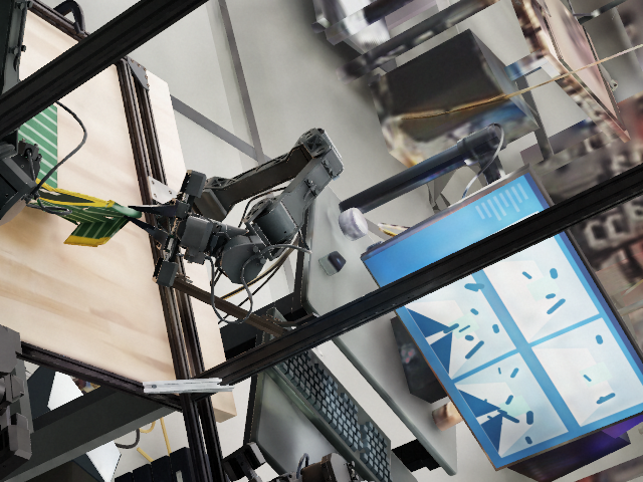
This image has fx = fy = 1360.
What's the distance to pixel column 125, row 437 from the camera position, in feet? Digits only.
12.4
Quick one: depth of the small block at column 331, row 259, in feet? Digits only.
9.2
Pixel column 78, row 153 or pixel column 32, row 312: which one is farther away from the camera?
pixel column 78, row 153
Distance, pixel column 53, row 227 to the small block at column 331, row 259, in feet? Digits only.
2.3
